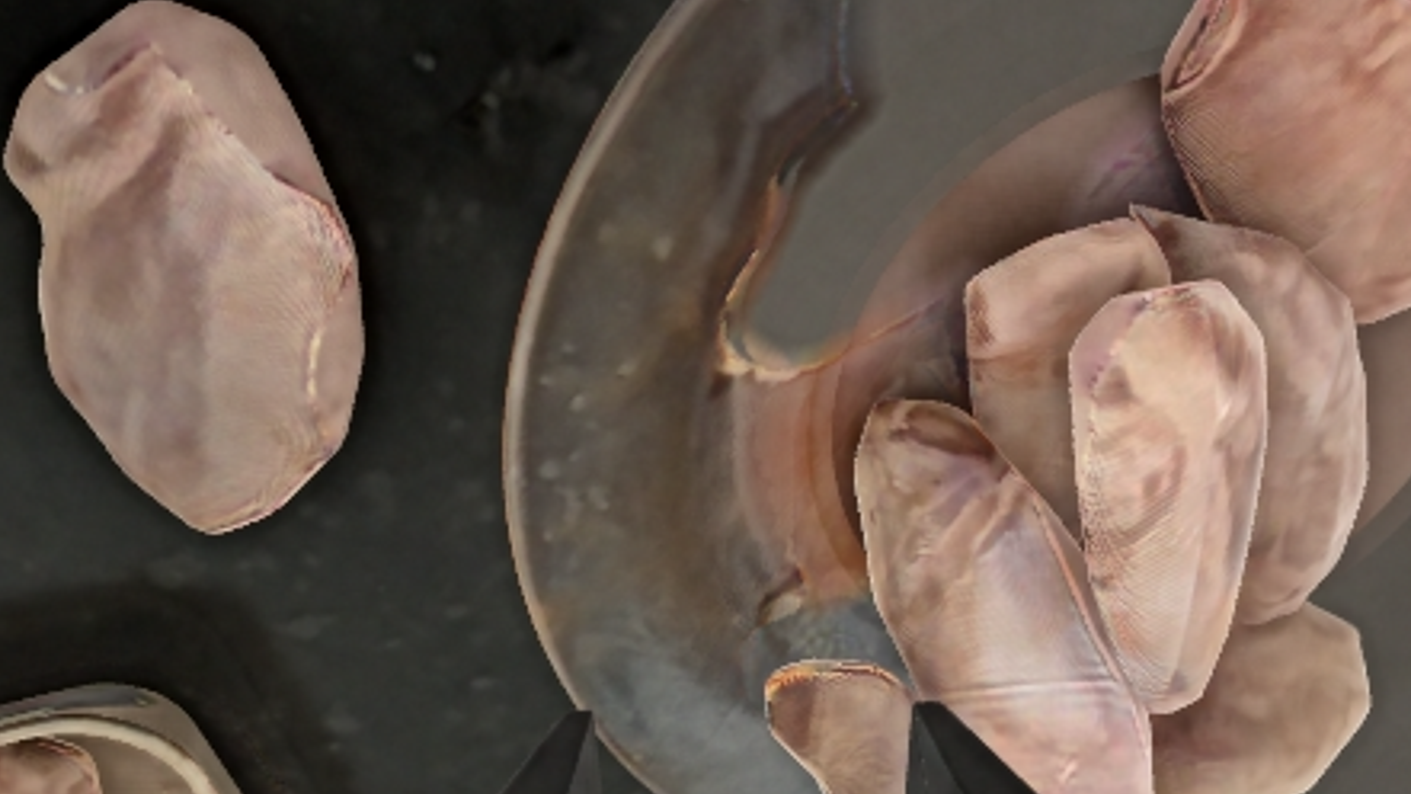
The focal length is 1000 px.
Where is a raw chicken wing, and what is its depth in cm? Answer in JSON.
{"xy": [164, 193], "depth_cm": 13.6}
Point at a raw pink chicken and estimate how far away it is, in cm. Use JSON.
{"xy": [1361, 158], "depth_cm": 15.0}
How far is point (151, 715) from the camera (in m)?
0.190
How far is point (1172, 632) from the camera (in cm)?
16.4
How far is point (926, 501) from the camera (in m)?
0.172
